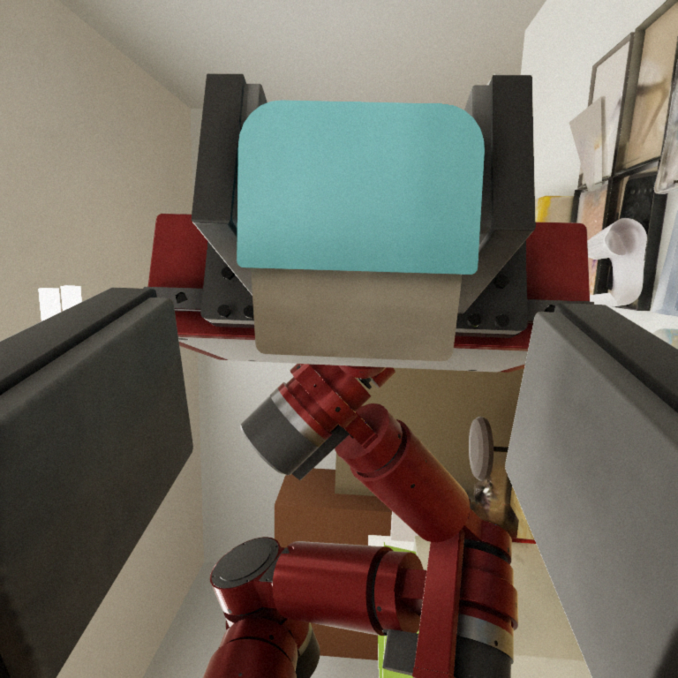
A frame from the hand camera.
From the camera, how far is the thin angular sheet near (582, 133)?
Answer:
About 67.2 cm
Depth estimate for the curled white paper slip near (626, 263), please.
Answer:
About 55.2 cm
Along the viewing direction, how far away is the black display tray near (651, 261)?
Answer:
About 51.5 cm
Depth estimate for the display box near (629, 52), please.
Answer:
About 56.4 cm
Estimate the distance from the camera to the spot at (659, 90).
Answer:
About 52.4 cm
